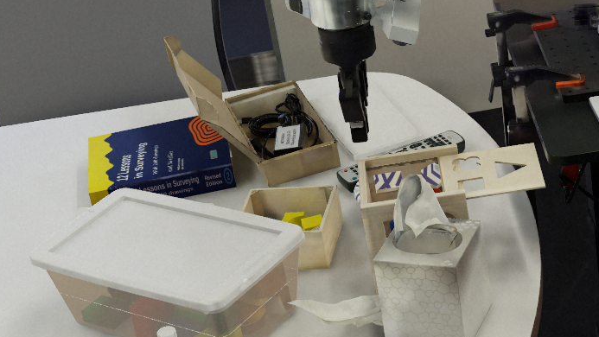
lens-to-surface at x=555, y=261 distance:
3.7 m
the wooden shape sorter cube at x=454, y=193 range from camera:
2.2 m
the crumpled white paper at x=363, y=309 camera range:
2.2 m
distant one of the tissue box at x=433, y=293, the surface at x=215, y=200:
the surface at x=215, y=200
the surface at x=266, y=111 to the tissue box at x=433, y=293 straight line:
0.8 m
